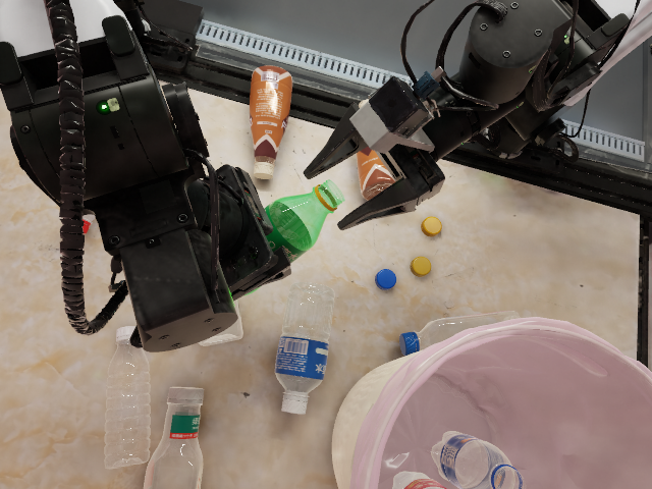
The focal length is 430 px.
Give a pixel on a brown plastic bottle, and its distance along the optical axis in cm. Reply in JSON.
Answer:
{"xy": [271, 90], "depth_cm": 61.7}

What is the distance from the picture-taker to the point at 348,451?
1.215 ft

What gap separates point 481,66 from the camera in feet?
1.053

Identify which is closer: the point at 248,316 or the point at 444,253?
the point at 248,316

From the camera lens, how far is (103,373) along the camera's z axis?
547mm

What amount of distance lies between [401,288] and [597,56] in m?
0.356

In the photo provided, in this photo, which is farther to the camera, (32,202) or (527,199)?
(527,199)

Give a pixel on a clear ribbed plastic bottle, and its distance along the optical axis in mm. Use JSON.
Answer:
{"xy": [133, 417], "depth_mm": 493}

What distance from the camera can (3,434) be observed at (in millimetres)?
516

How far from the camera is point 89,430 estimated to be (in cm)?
52.7

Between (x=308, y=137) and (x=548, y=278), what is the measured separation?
1.391 ft

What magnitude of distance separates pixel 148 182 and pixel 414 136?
0.205 metres

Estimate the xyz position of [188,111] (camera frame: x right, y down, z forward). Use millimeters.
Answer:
(-72, -70, 227)

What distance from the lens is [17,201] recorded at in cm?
59.5

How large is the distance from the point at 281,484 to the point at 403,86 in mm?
481

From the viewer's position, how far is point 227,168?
38.5cm

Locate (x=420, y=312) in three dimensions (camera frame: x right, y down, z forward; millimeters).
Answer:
(134, 96, 615)

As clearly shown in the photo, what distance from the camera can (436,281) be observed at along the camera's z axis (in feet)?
2.068

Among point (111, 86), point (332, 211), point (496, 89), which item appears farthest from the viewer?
point (332, 211)
